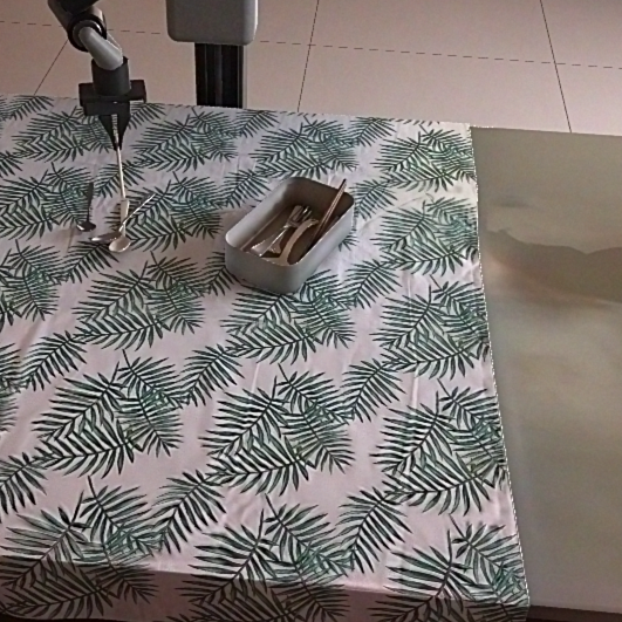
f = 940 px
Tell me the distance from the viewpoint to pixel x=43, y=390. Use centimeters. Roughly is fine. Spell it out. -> one hundred twenty-three centimetres
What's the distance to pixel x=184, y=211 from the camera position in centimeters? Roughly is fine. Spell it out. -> one hundred fifty-three centimetres
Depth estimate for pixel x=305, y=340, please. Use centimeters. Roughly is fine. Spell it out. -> one hundred thirty-three centimetres
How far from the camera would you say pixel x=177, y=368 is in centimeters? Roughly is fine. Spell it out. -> one hundred twenty-seven centimetres
